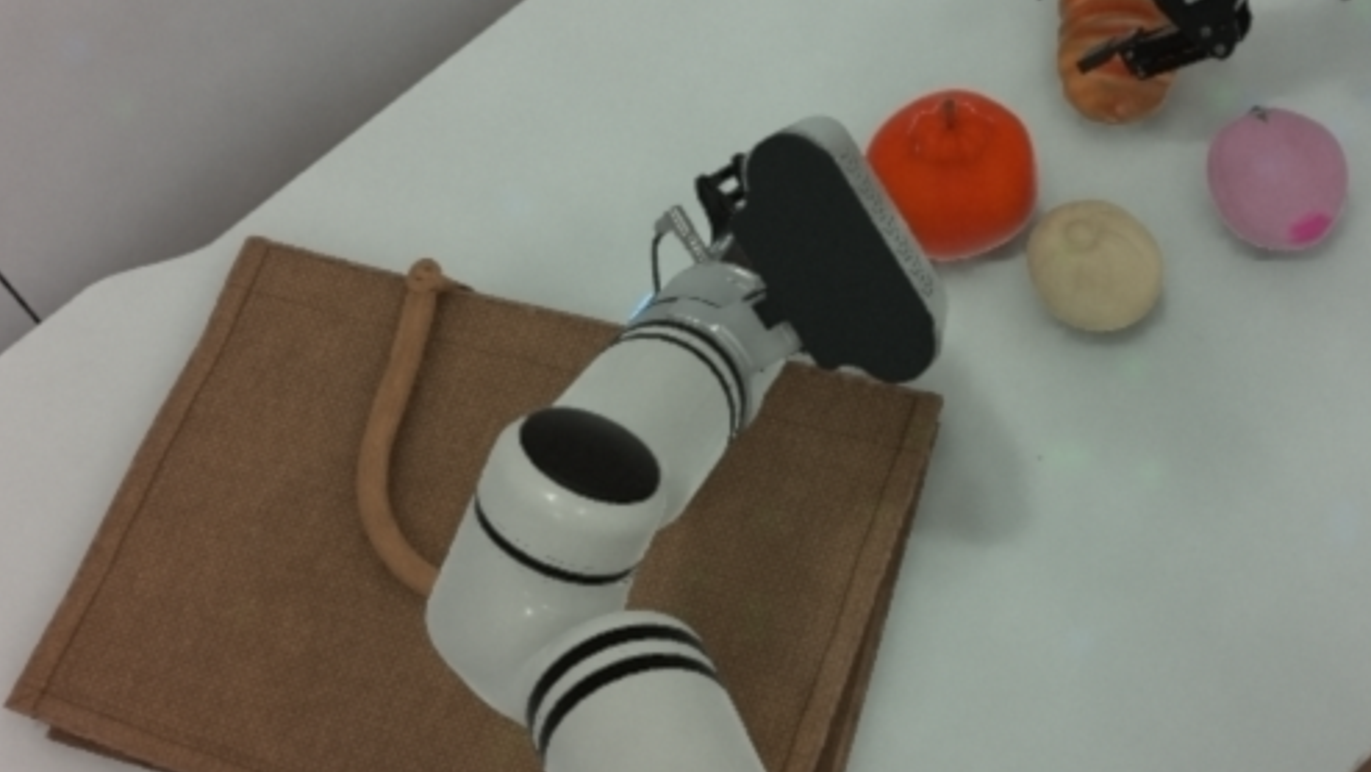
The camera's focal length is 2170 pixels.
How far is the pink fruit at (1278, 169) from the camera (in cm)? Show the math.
Real span ≈ 6.6 cm
Opposite edges: (1278, 108), (1278, 249)
Span in the image = 249 - 108 = 141 px
Depth = focal length · real span / span in the image = 2170 · 6.6 / 141 = 101.6 cm
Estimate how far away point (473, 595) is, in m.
0.680
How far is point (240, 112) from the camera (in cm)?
107.9
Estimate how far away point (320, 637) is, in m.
0.976
